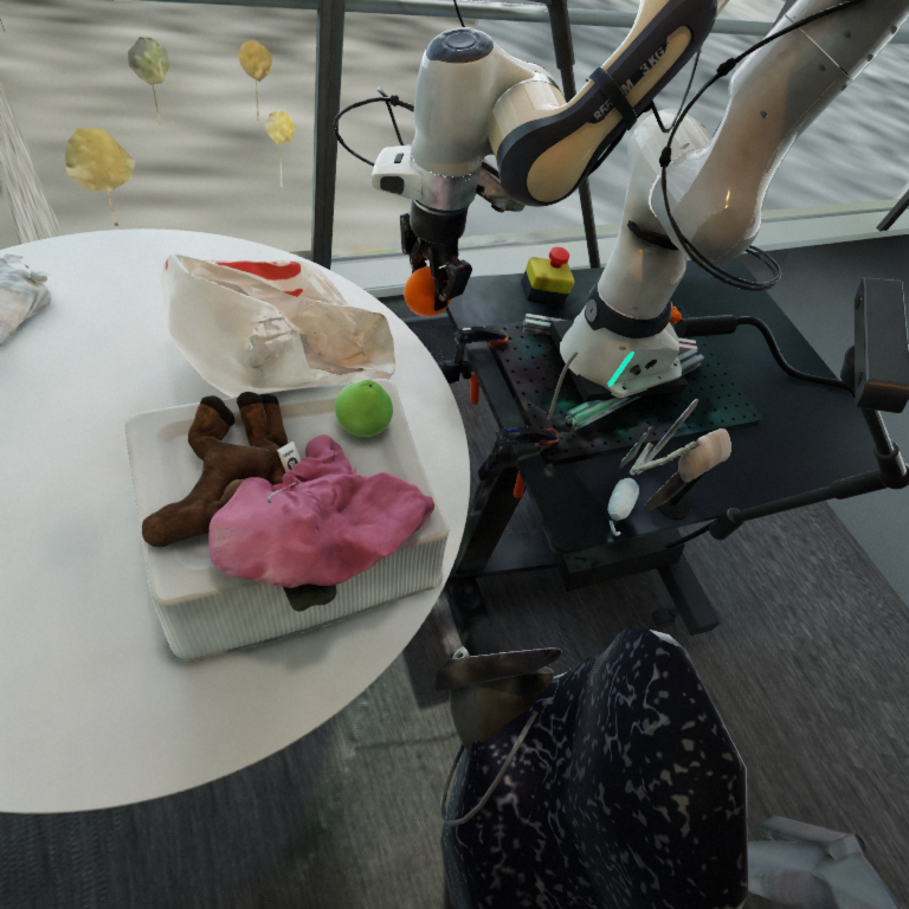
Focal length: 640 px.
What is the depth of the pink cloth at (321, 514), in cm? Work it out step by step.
True size: about 21.6 cm
Endpoints: (224, 573), (390, 474)
Size in pixels = sqrt((390 - 224)^2 + (573 - 474)^2) = 193 px
Distance = focal length * true size / size in pixels = 640 * 21.6 / 193 = 71.6 cm
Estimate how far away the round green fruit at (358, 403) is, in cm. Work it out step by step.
True size: about 7.7 cm
Endpoints: (343, 388), (384, 429)
Size in pixels = sqrt((384 - 343)^2 + (429 - 388)^2) = 58 px
Distance = focal length * true size / size in pixels = 640 * 7.7 / 58 = 85.0 cm
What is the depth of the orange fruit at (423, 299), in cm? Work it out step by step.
True size: about 6.7 cm
Endpoints: (412, 273), (431, 315)
Size in pixels = sqrt((431 - 412)^2 + (315 - 273)^2) = 46 px
Distance = focal length * true size / size in pixels = 640 * 6.7 / 46 = 93.2 cm
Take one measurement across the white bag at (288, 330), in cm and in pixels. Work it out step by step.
True size: about 35.1 cm
Endpoints: (166, 323), (392, 336)
Size in pixels = sqrt((392 - 166)^2 + (336 - 323)^2) = 226 px
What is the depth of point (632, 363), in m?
1.058
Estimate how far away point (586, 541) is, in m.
0.965
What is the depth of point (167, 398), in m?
1.033
